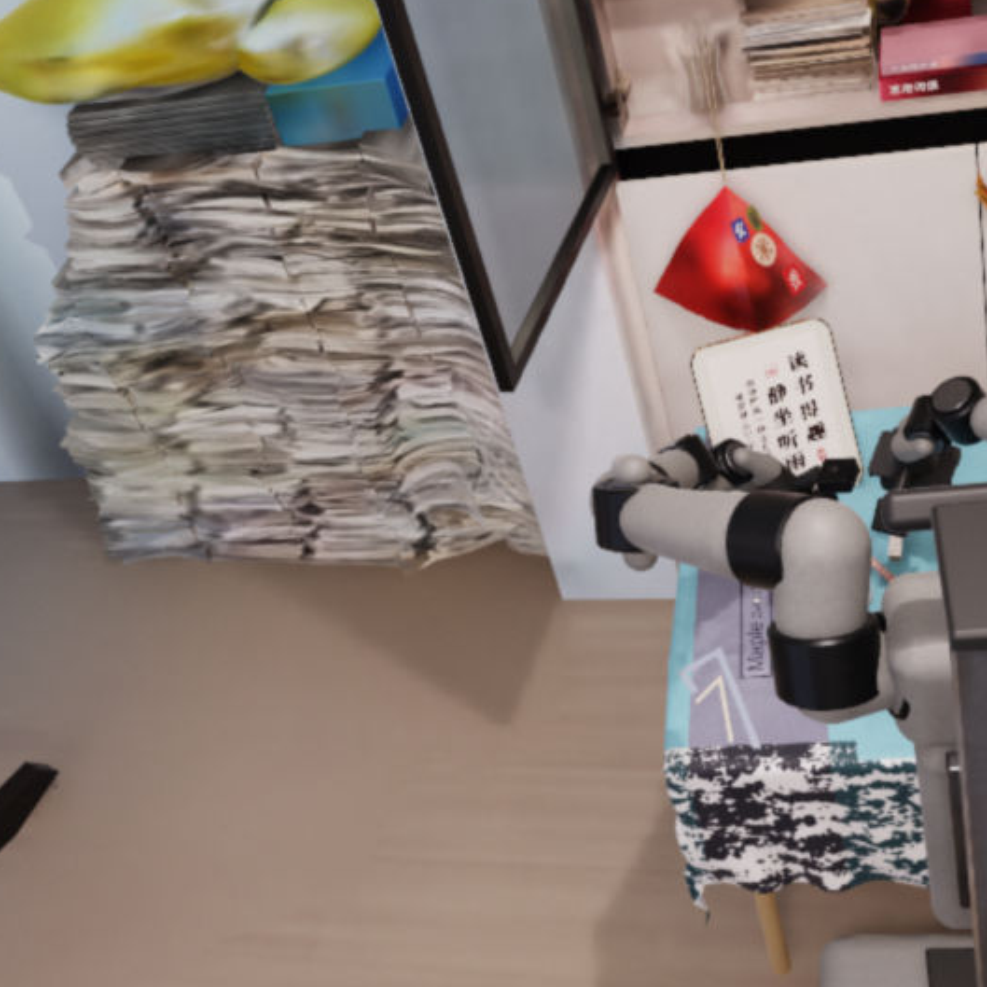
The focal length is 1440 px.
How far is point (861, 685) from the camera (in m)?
1.219
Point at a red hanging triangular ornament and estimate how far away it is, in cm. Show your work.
Pixel: (765, 286)
Edge pixels: (687, 231), (807, 305)
Span in the image = sqrt((807 - 687)**2 + (305 - 231)**2) = 141 px
True span ~ 21.5 cm
Depth = focal length * true span / span in the image = 1440 * 21.5 / 141 = 219.6 cm
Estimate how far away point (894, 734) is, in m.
1.692
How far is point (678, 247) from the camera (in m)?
2.229
